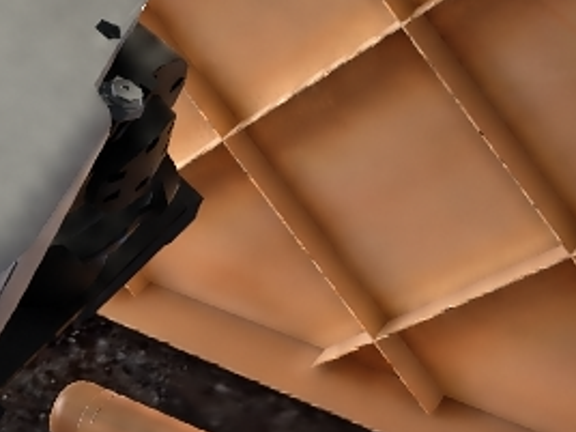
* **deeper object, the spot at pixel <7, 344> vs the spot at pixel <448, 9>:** The spot at pixel <448, 9>
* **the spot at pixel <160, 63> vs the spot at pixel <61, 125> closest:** The spot at pixel <61, 125>
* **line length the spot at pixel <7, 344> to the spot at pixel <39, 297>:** 2.1 cm
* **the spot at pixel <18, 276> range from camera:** 34.9 cm
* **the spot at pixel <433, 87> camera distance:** 69.5 cm
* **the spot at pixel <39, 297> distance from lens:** 52.5 cm
